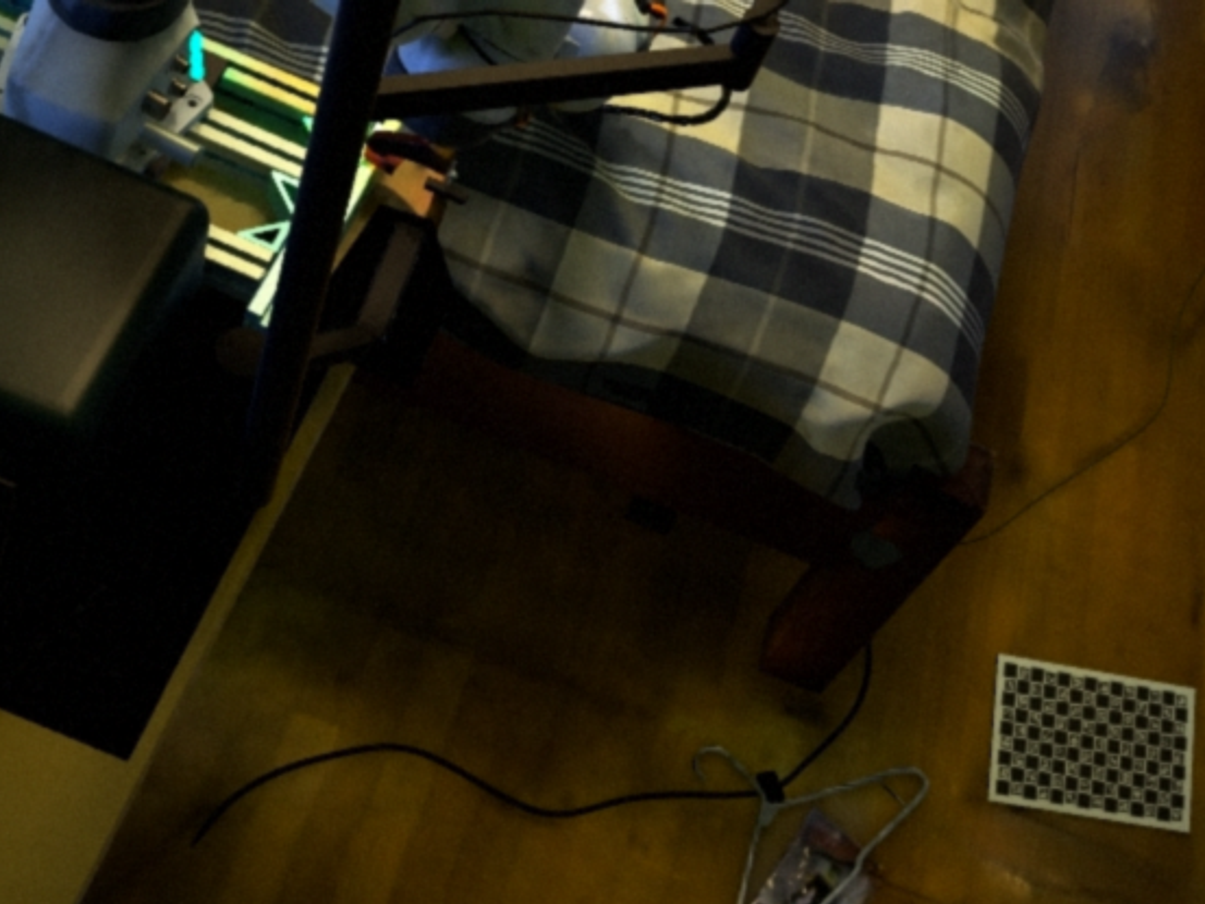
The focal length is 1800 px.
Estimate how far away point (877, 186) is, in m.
1.962
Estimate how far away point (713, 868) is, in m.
2.234
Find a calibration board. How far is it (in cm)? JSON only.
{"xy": [1132, 741], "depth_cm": 245.1}
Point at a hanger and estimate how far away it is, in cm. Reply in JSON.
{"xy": [765, 813], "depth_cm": 228.0}
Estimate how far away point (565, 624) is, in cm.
235.8
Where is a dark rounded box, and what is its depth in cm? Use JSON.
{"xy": [96, 249], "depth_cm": 143.6}
